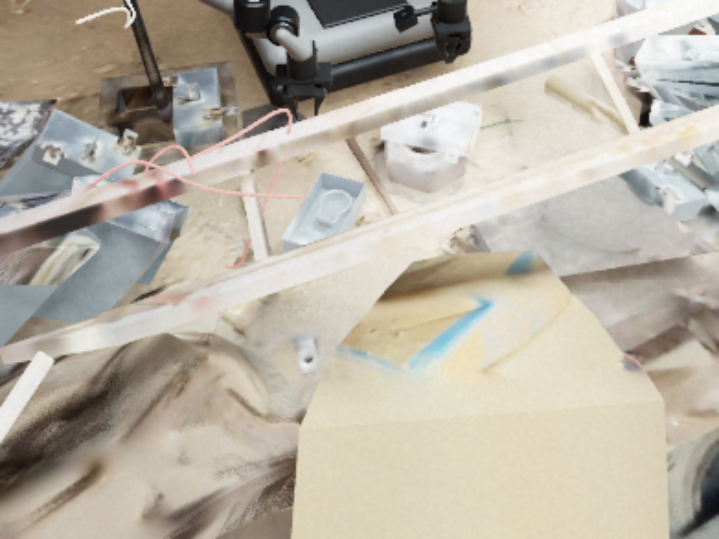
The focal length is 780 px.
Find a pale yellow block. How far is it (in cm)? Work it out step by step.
Pixel: (547, 427)
Opposite edges: (294, 507), (667, 507)
Size in pixels = 667 - 294 = 373 px
Real size ~ 46.9 cm
Depth = focal length * real size / size in pixels = 780 * 46.9 / 373 = 98.1 cm
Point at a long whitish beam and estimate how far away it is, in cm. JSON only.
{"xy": [589, 41], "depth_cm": 127.7}
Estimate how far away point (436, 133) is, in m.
1.533
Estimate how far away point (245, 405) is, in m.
1.174
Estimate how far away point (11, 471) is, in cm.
111.3
